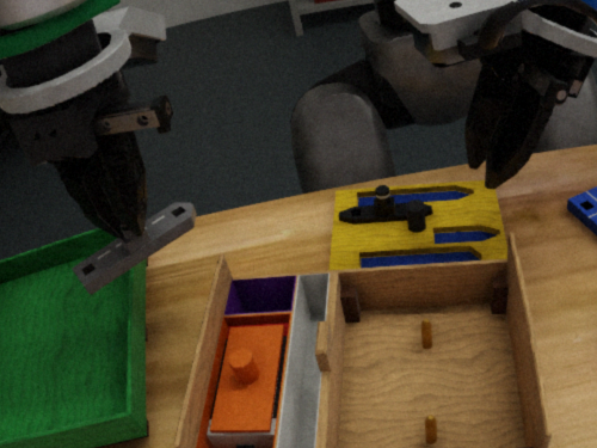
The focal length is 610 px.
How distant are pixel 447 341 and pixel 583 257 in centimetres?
12.4

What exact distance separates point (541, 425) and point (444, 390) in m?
0.088

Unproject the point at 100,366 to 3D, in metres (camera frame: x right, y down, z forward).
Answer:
(-0.133, 0.093, 0.387)

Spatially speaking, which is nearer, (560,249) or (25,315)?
(560,249)

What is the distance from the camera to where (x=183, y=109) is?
2160 millimetres

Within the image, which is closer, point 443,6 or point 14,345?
point 443,6

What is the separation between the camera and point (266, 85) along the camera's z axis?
216.6 centimetres

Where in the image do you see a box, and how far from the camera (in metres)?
(444, 374), 0.344 metres

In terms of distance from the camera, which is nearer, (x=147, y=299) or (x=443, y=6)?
(x=443, y=6)

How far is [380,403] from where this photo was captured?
13.33 inches

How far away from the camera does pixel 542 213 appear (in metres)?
0.438

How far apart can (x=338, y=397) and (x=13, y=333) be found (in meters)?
0.260

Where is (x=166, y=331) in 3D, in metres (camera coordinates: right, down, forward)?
(-0.094, 0.075, 0.420)

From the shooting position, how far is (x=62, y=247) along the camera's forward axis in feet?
1.545

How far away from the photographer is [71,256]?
47.7 cm

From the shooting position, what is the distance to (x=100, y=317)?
423 mm

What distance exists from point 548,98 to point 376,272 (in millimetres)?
147

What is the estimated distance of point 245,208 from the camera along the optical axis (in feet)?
1.672
